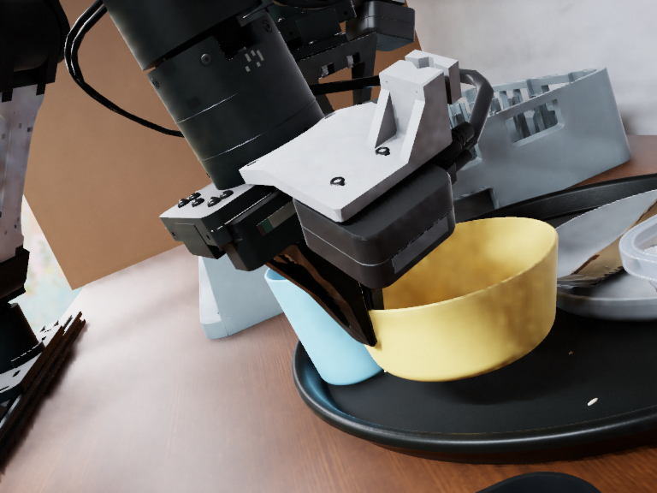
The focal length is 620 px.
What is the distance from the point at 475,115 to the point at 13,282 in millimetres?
583

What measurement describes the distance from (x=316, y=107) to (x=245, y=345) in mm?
349

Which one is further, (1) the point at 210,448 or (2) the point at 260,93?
(1) the point at 210,448

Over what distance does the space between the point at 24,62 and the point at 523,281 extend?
18.15 inches

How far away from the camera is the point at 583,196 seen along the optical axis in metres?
0.557

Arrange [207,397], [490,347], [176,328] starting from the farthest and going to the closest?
[176,328], [207,397], [490,347]

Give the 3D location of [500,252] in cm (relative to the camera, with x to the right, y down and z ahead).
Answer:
(10.1, 0.3, 36.6)

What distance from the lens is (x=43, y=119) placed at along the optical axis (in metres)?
1.154

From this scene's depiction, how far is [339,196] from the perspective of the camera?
0.194m

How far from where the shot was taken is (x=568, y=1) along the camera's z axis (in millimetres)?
776

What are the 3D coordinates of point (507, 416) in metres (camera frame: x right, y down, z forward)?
(0.091, 0.086, 0.315)

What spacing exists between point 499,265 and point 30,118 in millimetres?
445

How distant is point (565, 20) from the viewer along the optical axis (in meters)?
0.796

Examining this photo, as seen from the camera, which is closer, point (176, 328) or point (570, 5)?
point (176, 328)

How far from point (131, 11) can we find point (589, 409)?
10.45 inches

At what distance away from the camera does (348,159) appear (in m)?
0.210

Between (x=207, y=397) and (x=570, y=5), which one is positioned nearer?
(x=207, y=397)

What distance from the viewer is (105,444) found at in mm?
477

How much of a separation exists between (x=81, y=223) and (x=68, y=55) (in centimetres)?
102.1

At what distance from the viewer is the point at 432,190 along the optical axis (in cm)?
19.9

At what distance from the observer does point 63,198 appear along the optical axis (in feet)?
3.897

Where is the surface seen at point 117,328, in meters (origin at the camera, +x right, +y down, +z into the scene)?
(-0.272, 0.105, 0.804)

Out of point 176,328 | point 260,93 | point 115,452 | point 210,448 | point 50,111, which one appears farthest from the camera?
point 50,111
